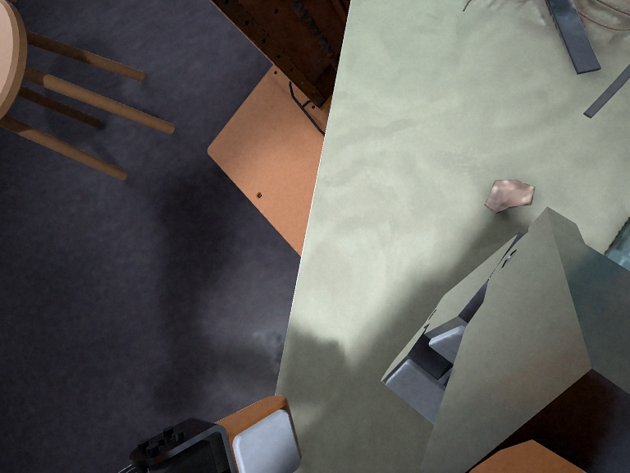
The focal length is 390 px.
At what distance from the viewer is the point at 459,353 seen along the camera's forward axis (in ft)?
0.22

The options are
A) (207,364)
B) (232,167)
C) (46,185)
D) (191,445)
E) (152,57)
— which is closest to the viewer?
(191,445)

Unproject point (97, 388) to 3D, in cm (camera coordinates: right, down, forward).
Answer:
(-72.9, 50.6, 131.0)

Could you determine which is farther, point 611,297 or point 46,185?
point 46,185

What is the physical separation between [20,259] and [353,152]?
5.611ft

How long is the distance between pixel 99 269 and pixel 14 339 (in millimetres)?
506

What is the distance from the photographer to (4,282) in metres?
1.52

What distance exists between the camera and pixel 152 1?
132.3 cm

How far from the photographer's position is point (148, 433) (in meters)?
1.22

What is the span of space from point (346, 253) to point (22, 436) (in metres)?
1.77

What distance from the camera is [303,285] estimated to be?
0.24m

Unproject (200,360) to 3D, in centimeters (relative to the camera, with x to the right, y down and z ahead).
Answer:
(-34.0, 37.0, 116.5)

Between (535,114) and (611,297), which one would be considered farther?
(535,114)

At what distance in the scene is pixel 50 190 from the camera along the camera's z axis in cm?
145.5

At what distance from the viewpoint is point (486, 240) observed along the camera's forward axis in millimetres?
201

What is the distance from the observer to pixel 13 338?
1482 millimetres

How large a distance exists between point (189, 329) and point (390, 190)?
1097mm
